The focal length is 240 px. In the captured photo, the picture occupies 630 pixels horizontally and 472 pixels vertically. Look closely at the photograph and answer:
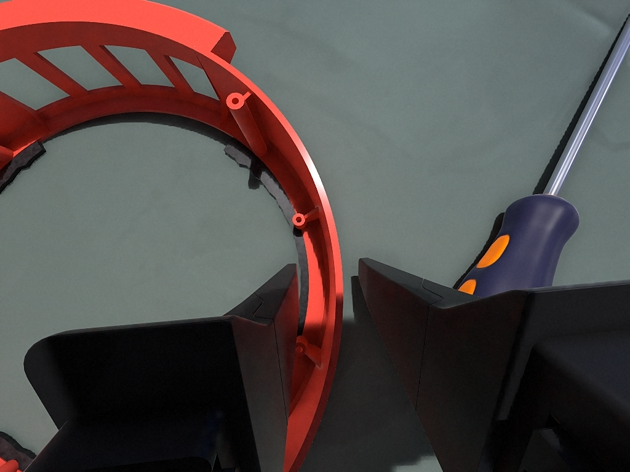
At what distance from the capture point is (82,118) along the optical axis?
136mm

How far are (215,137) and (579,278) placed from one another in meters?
0.21

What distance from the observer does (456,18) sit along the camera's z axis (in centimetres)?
14.3

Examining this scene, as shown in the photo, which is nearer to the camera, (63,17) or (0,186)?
(63,17)

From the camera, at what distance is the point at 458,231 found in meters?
0.13

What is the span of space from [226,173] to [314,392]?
0.12m

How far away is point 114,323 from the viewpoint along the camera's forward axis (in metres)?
0.12

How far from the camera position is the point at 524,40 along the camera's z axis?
141mm

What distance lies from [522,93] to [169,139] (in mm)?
205

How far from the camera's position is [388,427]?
11.7 cm

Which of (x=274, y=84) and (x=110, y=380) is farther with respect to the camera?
(x=274, y=84)

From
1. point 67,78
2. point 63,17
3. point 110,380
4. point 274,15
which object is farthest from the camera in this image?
point 274,15

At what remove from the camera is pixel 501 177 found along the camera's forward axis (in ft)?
0.43

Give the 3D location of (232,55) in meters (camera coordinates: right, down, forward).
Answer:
(-0.037, -0.081, 0.106)

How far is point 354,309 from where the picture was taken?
0.406ft

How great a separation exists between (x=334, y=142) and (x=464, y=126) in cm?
7.5

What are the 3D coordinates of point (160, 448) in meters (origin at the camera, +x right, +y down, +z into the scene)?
(-0.020, 0.028, 0.031)

